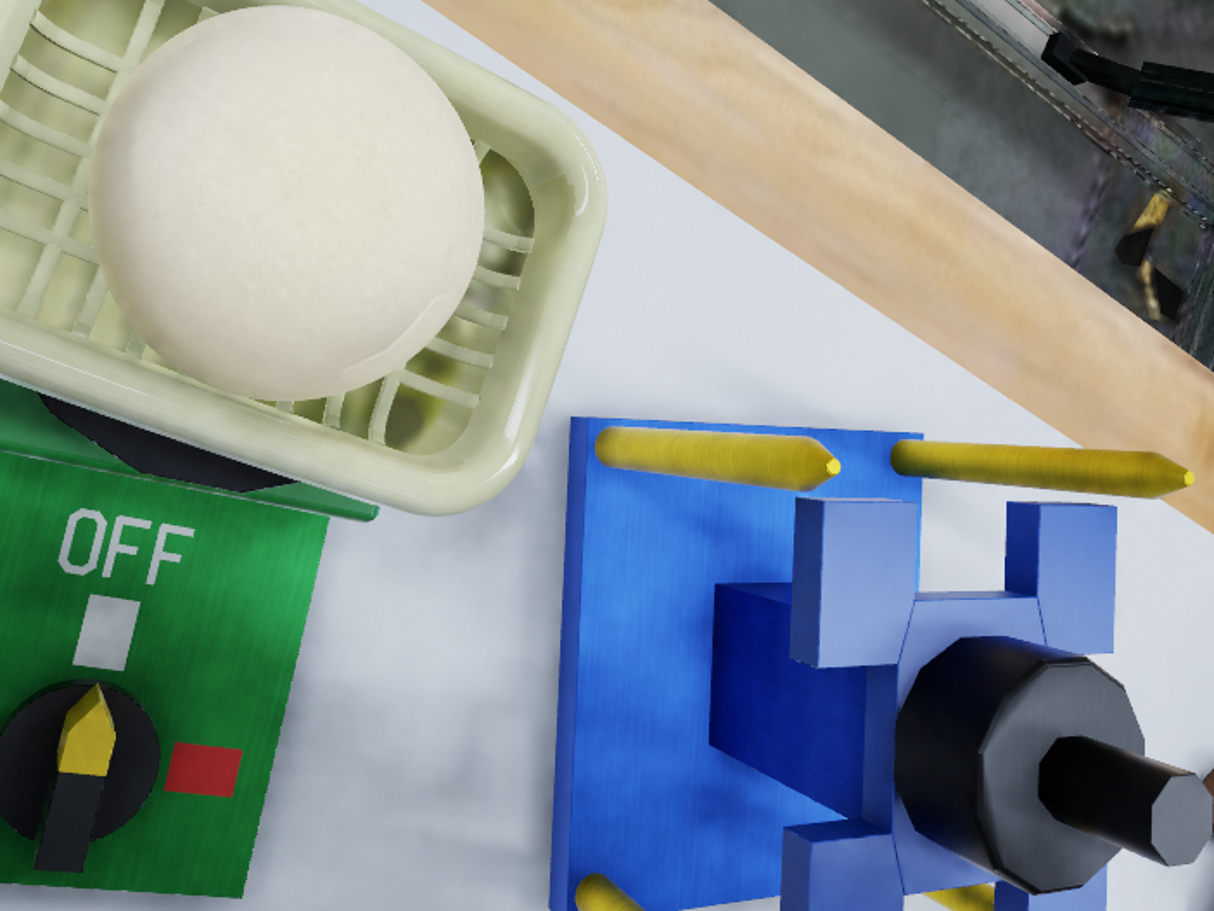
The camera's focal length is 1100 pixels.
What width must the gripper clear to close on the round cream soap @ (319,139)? About 2.5 inches, judging by the image.
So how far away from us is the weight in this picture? The depth is 10.3 inches.
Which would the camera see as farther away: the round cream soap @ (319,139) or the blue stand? The blue stand is the more distant one.
